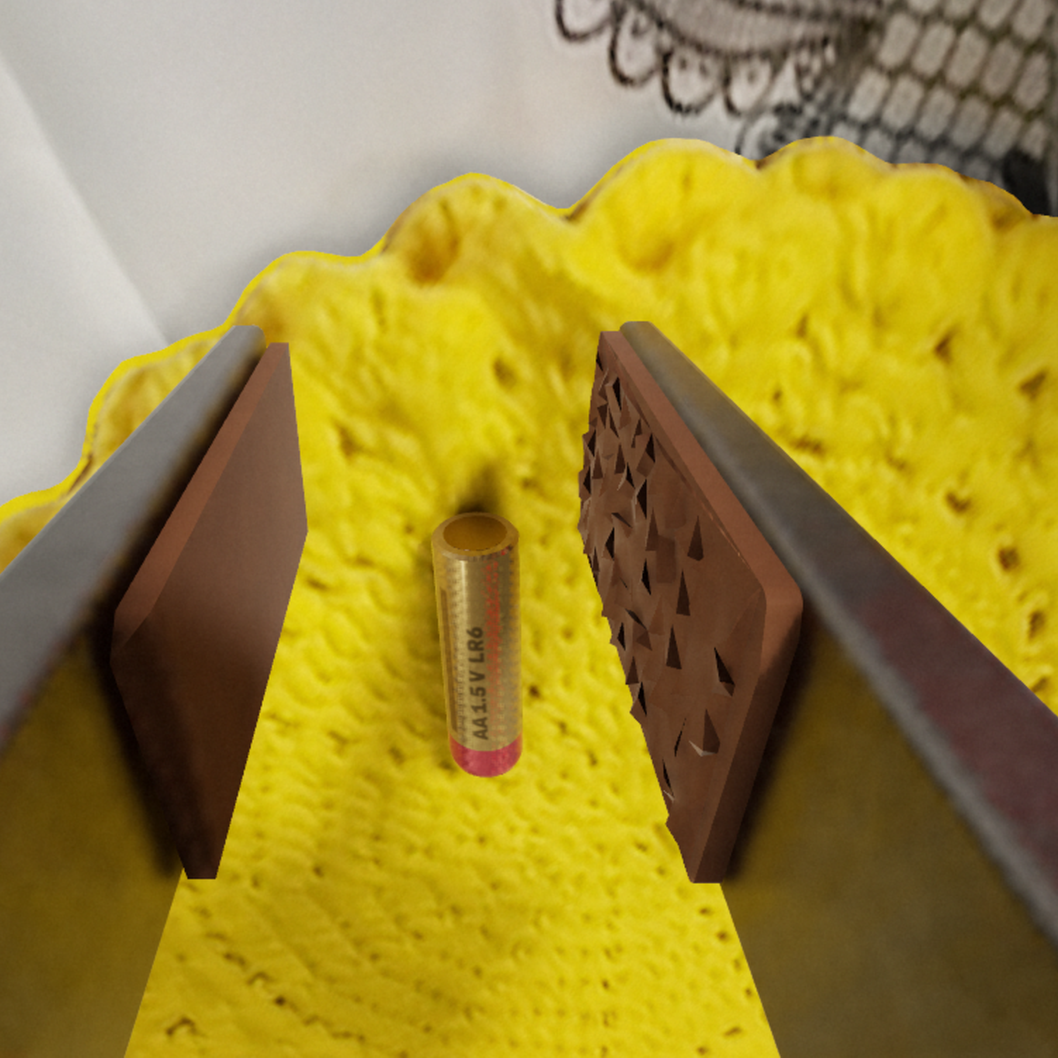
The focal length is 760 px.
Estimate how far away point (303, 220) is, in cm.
11.1
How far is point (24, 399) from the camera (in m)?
0.116
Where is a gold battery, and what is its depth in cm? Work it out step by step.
Pixel: (489, 729)
Opposite edges: (441, 645), (520, 643)
Apparent size = sqrt((520 - 441)^2 + (645 - 643)^2) = 79 px
True size ≈ 1.3 cm
Distance from the camera = focal length * true size / apparent size = 760 * 1.3 / 79 = 12.5 cm
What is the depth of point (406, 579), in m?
0.131
